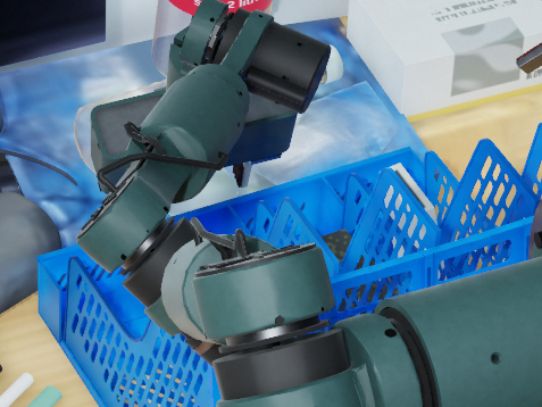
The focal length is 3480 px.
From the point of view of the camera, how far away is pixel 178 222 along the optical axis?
88.37 inches

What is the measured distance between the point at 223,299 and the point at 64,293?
2.679 feet

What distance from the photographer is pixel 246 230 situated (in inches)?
106.24

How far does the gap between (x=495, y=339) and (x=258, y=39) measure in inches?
23.21

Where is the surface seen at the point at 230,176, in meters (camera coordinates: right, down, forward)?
(-0.032, -0.021, 2.757)

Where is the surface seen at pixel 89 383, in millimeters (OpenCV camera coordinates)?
(-138, 136, 2634)

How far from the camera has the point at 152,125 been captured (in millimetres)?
2310

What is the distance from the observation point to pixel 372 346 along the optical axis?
6.257 feet

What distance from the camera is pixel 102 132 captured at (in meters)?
2.60

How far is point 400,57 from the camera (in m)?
2.85

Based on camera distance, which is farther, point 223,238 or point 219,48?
point 219,48

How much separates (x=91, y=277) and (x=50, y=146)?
0.880 feet

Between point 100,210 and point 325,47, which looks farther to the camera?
point 325,47

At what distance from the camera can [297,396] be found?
1.88m

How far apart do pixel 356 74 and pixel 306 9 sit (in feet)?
0.26

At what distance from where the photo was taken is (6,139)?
9.301 ft

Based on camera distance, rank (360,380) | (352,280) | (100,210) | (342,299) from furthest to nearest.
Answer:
(342,299), (352,280), (100,210), (360,380)
